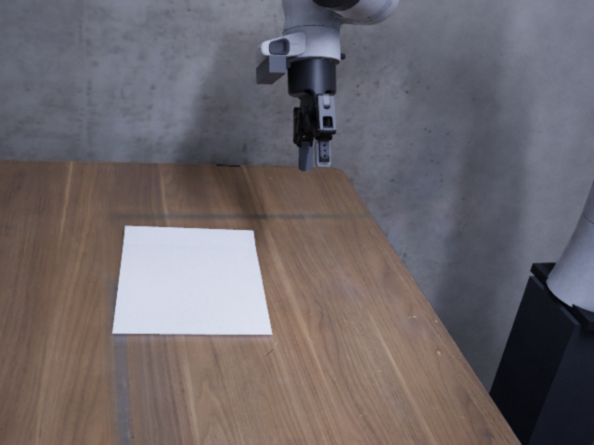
[request] Say which is nearer to the lens: the white paper near [188, 270] or the spot at pixel [87, 155]. Answer in a sentence.
[reply] I'd say the white paper near [188, 270].
[request] Please verify whether the lens is less than 2 feet from the spot at pixel [538, 410].
[reply] No
[request] how far between the white paper near [188, 270] and the spot at pixel [498, 243]
Report lengths in feet. Answer in a sentence.
[reply] They're about 3.0 feet apart.
[request] Which is the more faraway one, the spot at pixel [498, 243] or the spot at pixel [198, 211]? Answer in a sentence.
[reply] It's the spot at pixel [498, 243].
